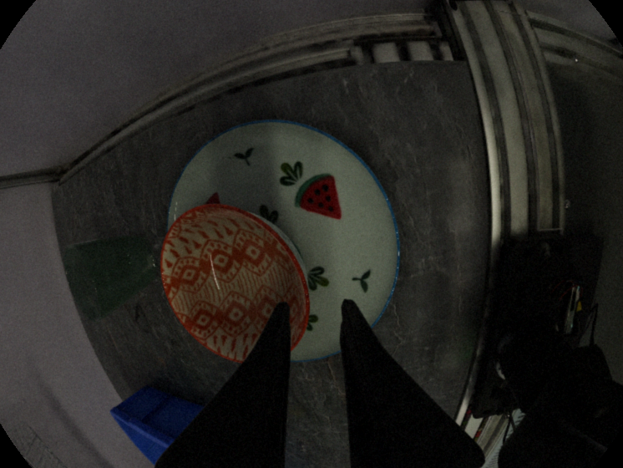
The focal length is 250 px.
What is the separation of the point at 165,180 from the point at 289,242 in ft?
0.547

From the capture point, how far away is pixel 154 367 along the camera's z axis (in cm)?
31.0

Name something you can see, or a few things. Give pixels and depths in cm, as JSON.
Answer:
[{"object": "green cup", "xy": [130, 259], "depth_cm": 20.9}]

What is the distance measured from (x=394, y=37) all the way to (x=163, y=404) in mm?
575

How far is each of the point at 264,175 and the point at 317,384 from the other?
0.214 metres

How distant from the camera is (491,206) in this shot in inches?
6.44

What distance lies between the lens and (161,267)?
164 mm

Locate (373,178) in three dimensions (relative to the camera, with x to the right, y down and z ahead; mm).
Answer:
(41, -37, 159)

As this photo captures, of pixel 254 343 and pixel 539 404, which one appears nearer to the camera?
pixel 539 404

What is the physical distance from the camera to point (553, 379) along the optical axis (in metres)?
0.076

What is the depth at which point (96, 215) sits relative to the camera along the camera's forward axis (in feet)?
0.893

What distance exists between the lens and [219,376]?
0.879ft

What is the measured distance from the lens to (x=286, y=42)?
20.6cm

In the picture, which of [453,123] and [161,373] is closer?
[453,123]

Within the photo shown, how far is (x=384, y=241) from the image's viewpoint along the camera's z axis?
17.3cm

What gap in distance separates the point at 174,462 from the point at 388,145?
0.198 meters

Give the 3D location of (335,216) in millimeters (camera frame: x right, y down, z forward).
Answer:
(18, -13, 185)

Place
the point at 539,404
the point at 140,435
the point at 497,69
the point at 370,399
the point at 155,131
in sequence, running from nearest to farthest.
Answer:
the point at 370,399
the point at 539,404
the point at 497,69
the point at 155,131
the point at 140,435
